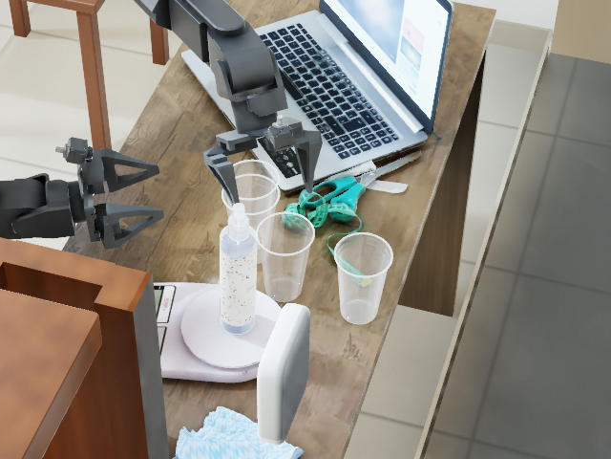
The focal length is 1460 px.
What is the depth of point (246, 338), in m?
1.918
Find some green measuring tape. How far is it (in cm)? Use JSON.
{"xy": [301, 209], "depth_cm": 210.3}
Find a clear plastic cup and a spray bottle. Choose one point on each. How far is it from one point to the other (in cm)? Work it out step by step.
Clear plastic cup: at (284, 238), depth ≈ 199.5 cm
Spray bottle: at (238, 272), depth ≈ 182.9 cm
Offset across the image ≈ 7.4 cm
Depth offset = 199.5 - 182.9 = 16.6 cm
Total distance = √(offset across the image² + depth offset²) = √(7.4² + 16.6²) = 18.2 cm
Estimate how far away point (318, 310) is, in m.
1.996
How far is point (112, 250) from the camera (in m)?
2.083
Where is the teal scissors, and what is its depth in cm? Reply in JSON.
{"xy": [354, 192], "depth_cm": 214.1}
